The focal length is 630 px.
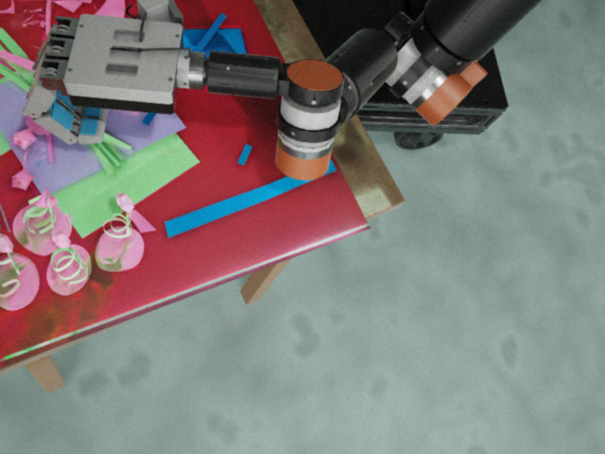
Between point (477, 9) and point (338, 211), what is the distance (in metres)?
0.319

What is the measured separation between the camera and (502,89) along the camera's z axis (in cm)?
155.6

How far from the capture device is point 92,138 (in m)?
0.758

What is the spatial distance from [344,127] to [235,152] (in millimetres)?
176

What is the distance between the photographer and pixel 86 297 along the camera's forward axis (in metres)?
0.760

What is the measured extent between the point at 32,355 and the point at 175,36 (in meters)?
0.397

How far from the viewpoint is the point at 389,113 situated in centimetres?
155.6

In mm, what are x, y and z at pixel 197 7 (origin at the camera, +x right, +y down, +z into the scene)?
(-160, -334, 958)

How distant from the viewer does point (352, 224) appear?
2.927 feet

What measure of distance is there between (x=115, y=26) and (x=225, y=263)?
31.5 centimetres

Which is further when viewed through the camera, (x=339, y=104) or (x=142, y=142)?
(x=142, y=142)

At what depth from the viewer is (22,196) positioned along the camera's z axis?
78.4 centimetres

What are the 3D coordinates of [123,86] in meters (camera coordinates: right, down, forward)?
(-0.189, -0.148, 0.664)

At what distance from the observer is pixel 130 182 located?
82.6cm

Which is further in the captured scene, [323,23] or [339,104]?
[323,23]

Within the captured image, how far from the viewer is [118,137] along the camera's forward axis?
0.841 metres

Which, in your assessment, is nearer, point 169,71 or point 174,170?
point 169,71
